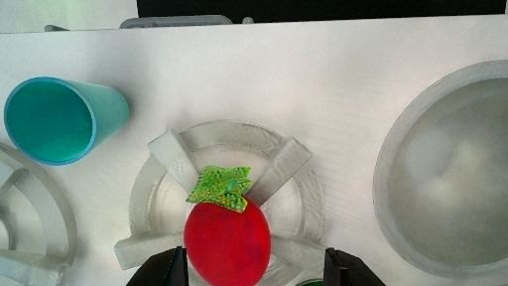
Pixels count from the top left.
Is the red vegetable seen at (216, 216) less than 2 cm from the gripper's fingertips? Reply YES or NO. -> NO
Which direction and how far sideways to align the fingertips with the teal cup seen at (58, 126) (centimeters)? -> Left: 10.7 cm
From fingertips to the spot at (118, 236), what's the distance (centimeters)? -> About 13.1 cm
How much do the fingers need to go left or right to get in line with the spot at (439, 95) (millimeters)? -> Right: 121 mm
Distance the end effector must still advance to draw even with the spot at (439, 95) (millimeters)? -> About 95 mm
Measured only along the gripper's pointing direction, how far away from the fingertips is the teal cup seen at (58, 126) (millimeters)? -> About 57 mm
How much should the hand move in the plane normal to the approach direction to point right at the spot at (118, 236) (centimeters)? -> Left: 9.5 cm / down: 3.7 cm
